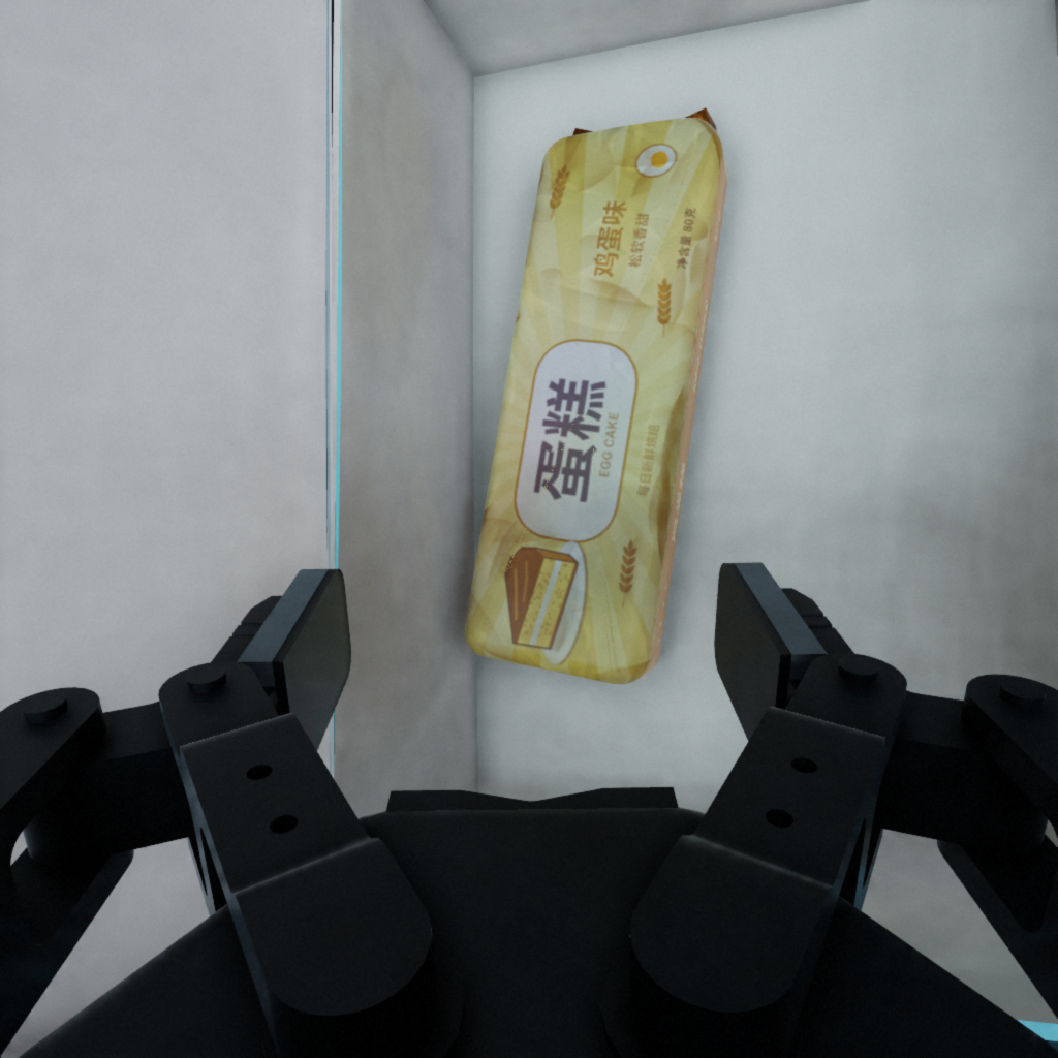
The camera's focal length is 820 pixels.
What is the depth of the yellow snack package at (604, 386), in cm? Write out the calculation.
True size: about 17.6 cm
Edges: (557, 672), (648, 122)
Apparent size = sqrt((648 - 557)^2 + (672 - 122)^2) = 557 px
Depth = focal length * true size / apparent size = 820 * 17.6 / 557 = 25.9 cm
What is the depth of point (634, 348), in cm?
25.4
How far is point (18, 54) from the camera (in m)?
0.174
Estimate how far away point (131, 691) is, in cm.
17.7
